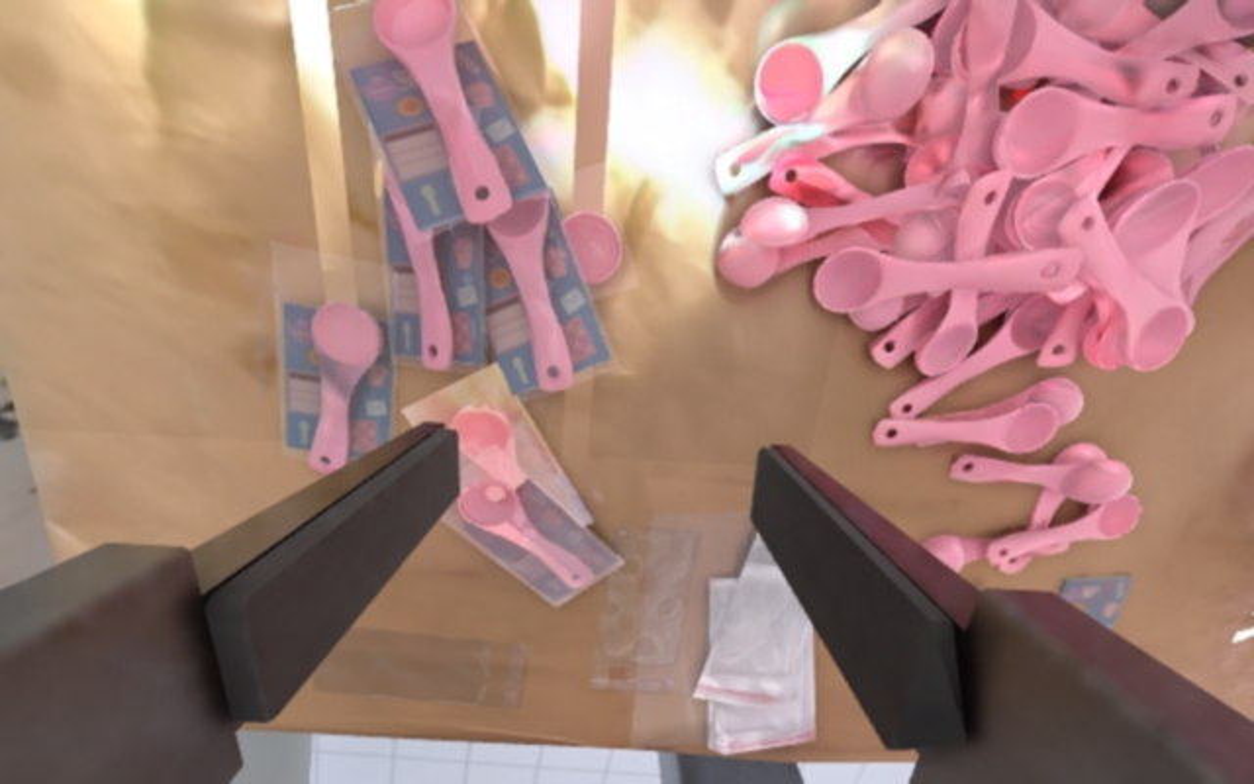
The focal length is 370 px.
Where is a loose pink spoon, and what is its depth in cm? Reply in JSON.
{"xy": [1196, 26], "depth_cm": 17.1}
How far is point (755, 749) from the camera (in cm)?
32.8
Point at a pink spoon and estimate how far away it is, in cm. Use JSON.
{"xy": [1157, 338], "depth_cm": 20.5}
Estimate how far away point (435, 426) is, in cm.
7.0
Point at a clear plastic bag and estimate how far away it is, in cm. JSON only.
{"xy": [639, 608], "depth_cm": 28.0}
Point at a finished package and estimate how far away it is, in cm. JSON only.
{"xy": [404, 57], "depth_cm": 15.9}
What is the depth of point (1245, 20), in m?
0.176
